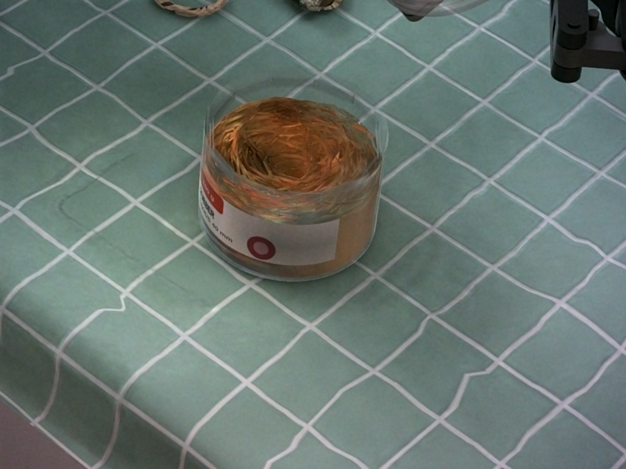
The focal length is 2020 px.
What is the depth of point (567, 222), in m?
1.017
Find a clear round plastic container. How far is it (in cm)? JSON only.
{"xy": [291, 187], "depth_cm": 95.4}
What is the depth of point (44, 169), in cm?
101.1
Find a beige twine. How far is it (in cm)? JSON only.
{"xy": [168, 6], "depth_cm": 110.1}
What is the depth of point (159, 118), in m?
1.045
